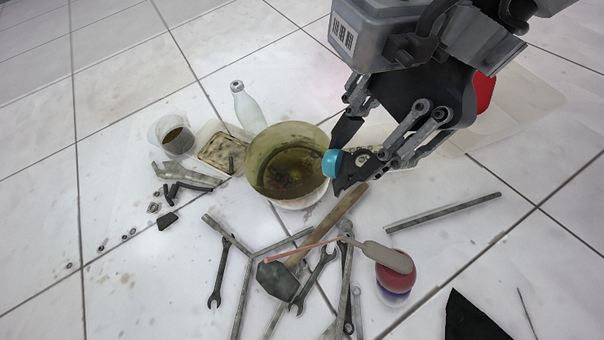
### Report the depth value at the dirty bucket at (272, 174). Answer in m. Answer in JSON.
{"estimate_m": 0.451}

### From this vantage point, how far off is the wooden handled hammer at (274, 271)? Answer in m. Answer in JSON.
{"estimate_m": 0.340}

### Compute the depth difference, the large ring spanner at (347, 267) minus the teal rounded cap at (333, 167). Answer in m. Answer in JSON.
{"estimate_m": 0.128}

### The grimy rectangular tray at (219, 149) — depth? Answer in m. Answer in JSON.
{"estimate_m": 0.508}

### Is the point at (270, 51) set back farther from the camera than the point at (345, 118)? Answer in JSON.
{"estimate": true}

